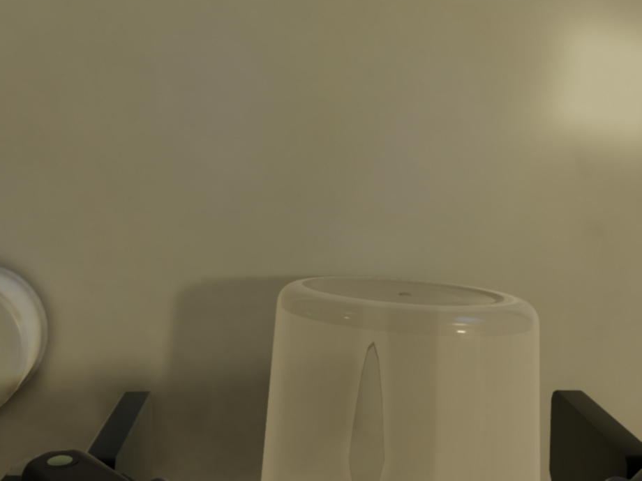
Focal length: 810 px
Operator: does the gripper's pointing line pass within 3 cm of pixel (289, 121)
Return a boolean.
Robot: false
Operator: does the gripper's pointing line pass within 5 cm of pixel (418, 69)
Return a boolean.
Robot: false
Operator: does the gripper's pointing line pass within 4 cm of pixel (26, 451)
Return a boolean.
Robot: false
